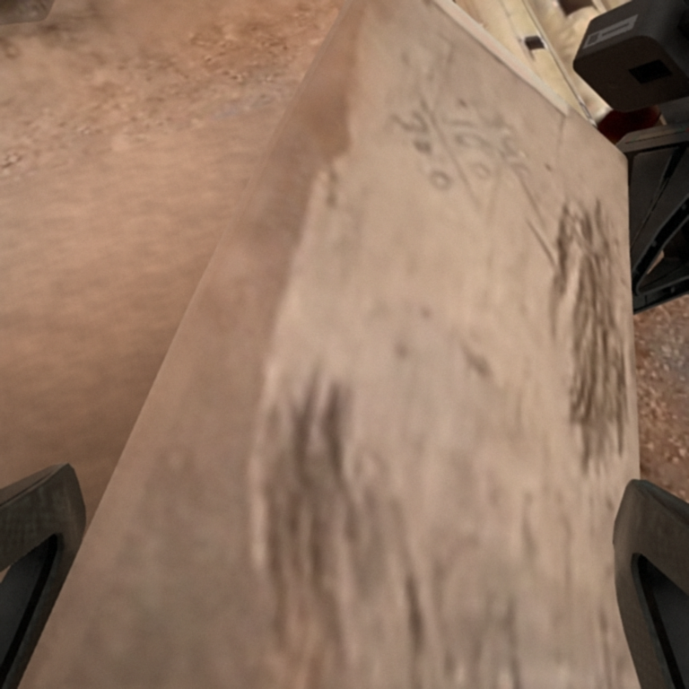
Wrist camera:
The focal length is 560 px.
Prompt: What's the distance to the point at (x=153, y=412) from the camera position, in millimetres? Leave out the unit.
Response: 100

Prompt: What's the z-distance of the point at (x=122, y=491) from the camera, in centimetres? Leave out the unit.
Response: 9.2

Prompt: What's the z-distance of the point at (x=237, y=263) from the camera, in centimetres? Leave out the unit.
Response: 11.8

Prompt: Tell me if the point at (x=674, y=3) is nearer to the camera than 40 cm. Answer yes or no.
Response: Yes

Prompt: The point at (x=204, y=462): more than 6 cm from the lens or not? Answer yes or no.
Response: Yes

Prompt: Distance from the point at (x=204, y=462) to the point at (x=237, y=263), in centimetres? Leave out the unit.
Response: 4.2

